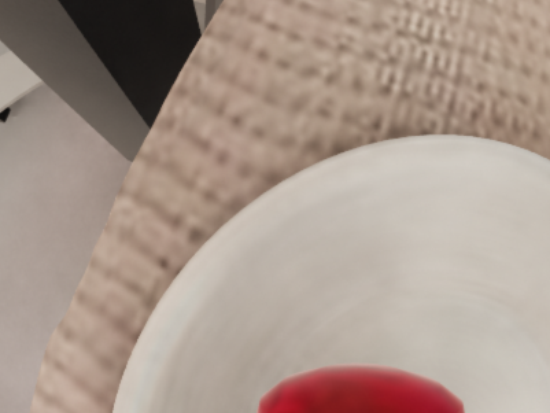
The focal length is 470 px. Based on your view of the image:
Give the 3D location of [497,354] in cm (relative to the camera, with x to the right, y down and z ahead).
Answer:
(6.7, 4.3, 12.3)

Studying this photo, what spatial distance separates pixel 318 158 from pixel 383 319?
49 mm

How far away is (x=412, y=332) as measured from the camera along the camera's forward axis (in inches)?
4.86

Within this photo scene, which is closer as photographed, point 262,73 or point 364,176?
point 364,176

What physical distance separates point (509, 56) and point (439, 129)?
4.2 cm

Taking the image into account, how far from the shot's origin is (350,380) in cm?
7.5

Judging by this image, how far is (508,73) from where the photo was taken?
0.14 m

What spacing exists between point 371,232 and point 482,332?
0.05 metres

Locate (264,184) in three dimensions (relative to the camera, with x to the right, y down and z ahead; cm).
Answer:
(-0.3, -0.6, 13.3)

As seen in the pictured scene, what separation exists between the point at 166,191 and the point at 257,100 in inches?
1.49

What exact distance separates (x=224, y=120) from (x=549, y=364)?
12.5 cm

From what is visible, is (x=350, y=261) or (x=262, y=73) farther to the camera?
(x=262, y=73)

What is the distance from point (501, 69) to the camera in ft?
0.47

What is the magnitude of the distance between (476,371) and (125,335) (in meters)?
0.10

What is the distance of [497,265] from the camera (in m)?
0.12

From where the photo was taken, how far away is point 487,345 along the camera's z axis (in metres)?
0.12

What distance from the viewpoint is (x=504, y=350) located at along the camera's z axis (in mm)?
123

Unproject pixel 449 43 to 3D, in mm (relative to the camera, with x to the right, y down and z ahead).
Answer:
(58, -56, 143)

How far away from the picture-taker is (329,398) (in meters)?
0.07

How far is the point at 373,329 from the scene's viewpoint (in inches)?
4.86
